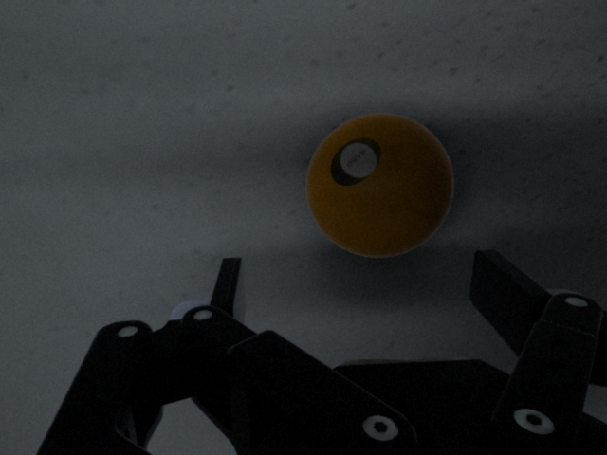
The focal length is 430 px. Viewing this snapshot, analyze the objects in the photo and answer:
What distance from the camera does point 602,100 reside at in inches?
8.11

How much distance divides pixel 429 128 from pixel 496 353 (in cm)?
15.4

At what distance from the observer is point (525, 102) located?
8.01 inches

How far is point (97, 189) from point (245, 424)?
15.4 centimetres

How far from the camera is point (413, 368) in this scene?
9.6 centimetres

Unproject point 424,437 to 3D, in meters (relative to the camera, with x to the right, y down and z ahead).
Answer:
(0.021, 0.037, 0.078)

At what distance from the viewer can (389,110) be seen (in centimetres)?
20.0

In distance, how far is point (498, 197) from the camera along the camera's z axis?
22.4 cm

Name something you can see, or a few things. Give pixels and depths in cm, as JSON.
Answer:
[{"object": "orange fruit", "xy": [398, 180], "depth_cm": 15.7}]

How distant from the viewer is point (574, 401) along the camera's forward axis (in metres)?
0.077

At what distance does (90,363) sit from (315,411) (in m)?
0.052

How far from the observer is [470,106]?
20.2cm

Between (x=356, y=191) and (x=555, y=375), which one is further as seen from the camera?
(x=356, y=191)

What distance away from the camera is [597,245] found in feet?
0.794

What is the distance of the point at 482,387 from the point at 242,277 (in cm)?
8.6

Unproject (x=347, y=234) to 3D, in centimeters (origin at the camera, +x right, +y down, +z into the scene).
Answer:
(1.7, 0.3, 16.9)

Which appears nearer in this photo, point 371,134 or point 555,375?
point 555,375

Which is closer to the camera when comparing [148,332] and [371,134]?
[148,332]
